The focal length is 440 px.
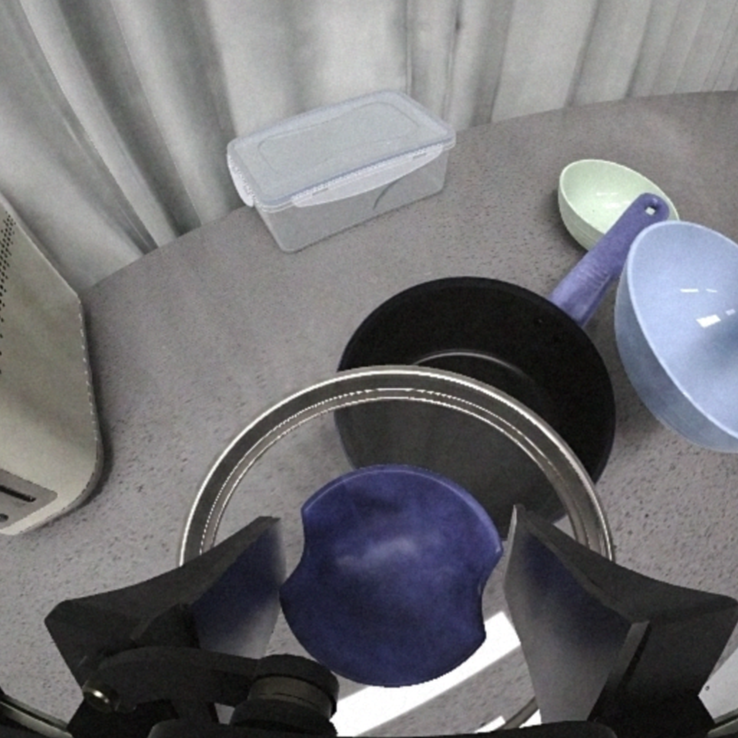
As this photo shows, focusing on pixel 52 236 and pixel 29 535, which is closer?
pixel 29 535

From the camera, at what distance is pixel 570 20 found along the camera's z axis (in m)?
0.431

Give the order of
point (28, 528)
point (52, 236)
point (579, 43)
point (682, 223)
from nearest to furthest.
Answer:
point (682, 223), point (28, 528), point (52, 236), point (579, 43)

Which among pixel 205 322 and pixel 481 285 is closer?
pixel 481 285

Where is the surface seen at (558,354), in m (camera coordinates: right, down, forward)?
(0.131, -0.011, 0.287)

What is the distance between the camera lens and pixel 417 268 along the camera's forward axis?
1.309ft

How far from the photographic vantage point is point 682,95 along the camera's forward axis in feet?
1.994

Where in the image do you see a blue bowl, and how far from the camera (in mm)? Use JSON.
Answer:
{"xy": [701, 331], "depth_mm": 217}

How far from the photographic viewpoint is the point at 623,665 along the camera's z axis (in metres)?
0.048

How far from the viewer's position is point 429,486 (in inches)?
4.55

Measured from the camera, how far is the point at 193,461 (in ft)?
1.064

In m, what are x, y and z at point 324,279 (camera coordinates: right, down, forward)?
(-0.041, -0.082, 0.399)

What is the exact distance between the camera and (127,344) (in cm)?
38.2

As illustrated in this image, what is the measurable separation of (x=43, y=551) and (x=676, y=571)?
52.2cm

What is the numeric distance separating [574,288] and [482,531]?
0.756ft

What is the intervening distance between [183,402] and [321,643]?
0.961 feet

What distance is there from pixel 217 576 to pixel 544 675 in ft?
0.236

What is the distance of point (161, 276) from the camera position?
16.50 inches
